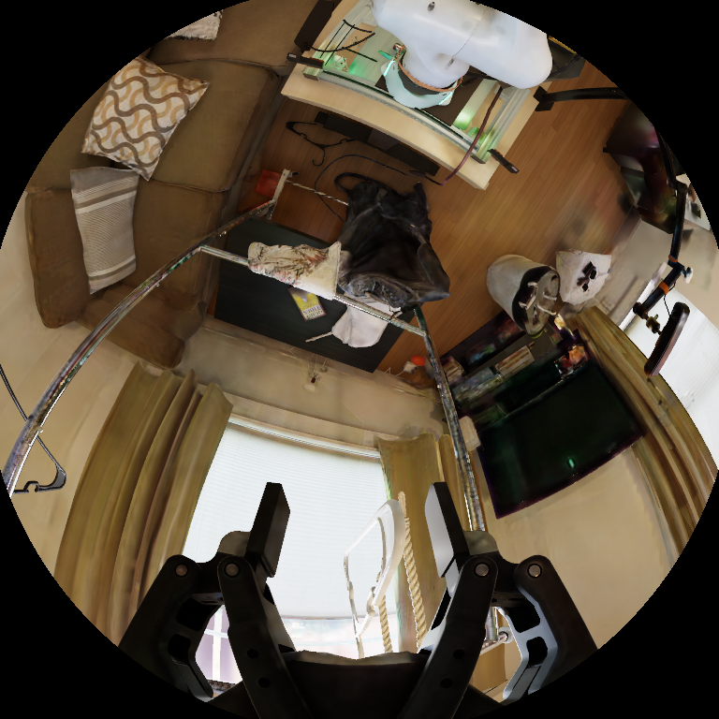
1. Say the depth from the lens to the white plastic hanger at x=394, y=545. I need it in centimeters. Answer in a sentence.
In this image, the depth of the white plastic hanger at x=394, y=545 is roughly 11.8cm.
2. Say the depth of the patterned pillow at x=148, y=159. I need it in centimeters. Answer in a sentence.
In this image, the depth of the patterned pillow at x=148, y=159 is roughly 52.5cm.
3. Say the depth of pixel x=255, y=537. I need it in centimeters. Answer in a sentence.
In this image, the depth of pixel x=255, y=537 is roughly 7.0cm.
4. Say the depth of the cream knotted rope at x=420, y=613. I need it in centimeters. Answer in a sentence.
In this image, the depth of the cream knotted rope at x=420, y=613 is roughly 18.7cm.
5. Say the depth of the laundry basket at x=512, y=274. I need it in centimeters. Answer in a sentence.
In this image, the depth of the laundry basket at x=512, y=274 is roughly 127.2cm.
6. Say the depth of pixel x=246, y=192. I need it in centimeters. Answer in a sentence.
In this image, the depth of pixel x=246, y=192 is roughly 110.5cm.
